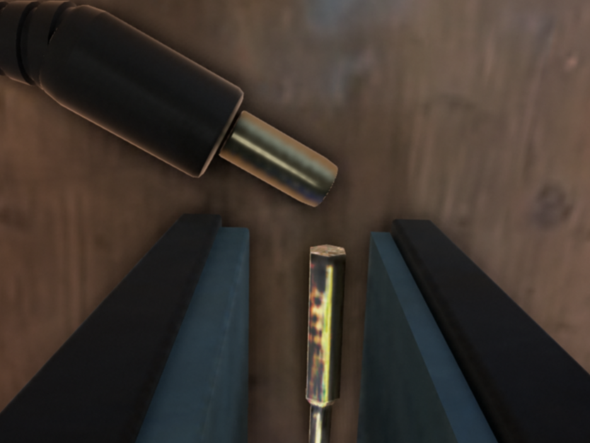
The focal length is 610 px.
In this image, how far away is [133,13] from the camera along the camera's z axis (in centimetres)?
6.3

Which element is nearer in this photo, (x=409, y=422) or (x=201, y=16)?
(x=409, y=422)

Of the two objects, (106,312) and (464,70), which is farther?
(464,70)

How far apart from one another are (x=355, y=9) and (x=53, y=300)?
1.86 inches

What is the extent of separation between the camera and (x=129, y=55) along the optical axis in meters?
0.055

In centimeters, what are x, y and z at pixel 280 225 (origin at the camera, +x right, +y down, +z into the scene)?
(-0.2, 0.0, 6.9)

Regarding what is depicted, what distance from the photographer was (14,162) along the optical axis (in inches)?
2.65

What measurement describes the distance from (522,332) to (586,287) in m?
0.038

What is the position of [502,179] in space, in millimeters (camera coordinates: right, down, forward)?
(23, -5, 68)

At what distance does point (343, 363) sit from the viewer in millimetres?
74

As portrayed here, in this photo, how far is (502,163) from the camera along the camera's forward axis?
0.221ft

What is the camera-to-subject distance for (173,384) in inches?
1.33

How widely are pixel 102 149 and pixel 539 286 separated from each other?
0.052 meters

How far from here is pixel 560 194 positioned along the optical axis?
0.225ft

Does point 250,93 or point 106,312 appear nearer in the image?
point 106,312

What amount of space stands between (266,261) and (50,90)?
0.095ft

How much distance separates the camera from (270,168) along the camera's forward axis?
6.3 centimetres

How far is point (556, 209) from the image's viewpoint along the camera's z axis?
0.226 feet

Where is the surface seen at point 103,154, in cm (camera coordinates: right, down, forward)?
(-2.1, -0.7, 6.7)

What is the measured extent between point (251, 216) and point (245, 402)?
0.020 meters
